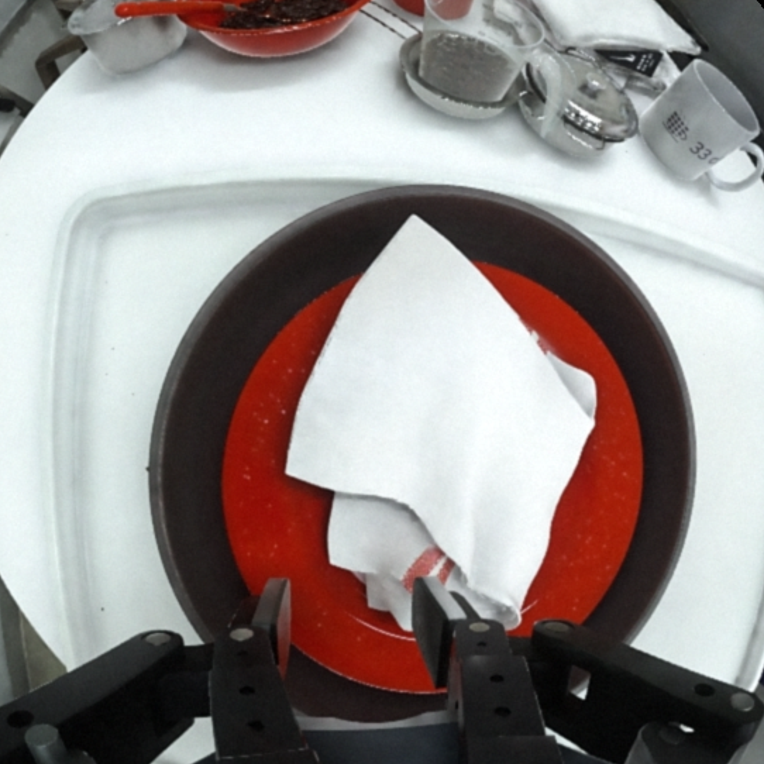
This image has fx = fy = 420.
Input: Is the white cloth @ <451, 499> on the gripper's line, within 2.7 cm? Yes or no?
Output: no
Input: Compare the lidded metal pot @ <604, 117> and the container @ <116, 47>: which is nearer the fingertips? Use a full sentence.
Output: Of the container @ <116, 47> and the lidded metal pot @ <604, 117>, the fingertips are closer to the lidded metal pot.
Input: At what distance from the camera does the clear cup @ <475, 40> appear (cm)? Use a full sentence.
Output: The photo places the clear cup @ <475, 40> at a depth of 16 cm.
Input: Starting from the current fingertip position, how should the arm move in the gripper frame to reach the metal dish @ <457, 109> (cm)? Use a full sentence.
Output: The three-part move needed to put the fingertips on the metal dish is 9 cm to the right, 29 cm up and 10 cm forward.
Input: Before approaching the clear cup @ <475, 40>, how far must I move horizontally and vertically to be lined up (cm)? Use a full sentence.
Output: Lining up the fingers on the clear cup @ <475, 40> means moving them 8 cm to the right and 29 cm up.
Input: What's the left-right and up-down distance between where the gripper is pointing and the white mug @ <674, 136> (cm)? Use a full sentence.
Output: The alignment correction needed for the white mug @ <674, 136> in the tool frame is 29 cm to the right and 31 cm up.
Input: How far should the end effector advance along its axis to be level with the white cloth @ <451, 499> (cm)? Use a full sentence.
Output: Depth-wise, along the approach, the white cloth @ <451, 499> lies in front of the fingers by 6 cm.
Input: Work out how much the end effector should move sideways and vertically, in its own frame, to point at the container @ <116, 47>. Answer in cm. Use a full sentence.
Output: Move the gripper 18 cm to the left and 38 cm up.
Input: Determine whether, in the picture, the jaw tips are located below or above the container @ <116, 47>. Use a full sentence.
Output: The jaw tips appear below the container @ <116, 47> in the picture.
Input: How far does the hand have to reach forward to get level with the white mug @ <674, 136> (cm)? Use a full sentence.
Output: The approach depth from the fingertips to the white mug @ <674, 136> is about 8 cm.
